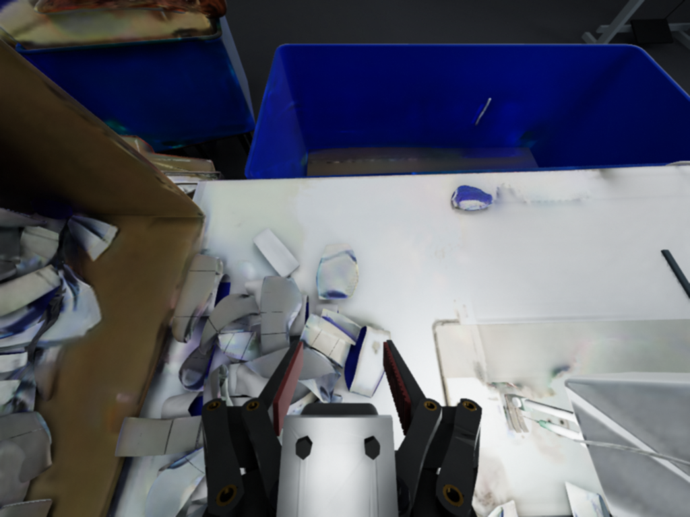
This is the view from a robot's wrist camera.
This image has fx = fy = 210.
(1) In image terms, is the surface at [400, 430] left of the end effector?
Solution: No
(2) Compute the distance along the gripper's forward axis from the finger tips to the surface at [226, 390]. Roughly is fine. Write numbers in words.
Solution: Four centimetres
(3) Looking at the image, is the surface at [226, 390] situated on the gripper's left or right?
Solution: Left
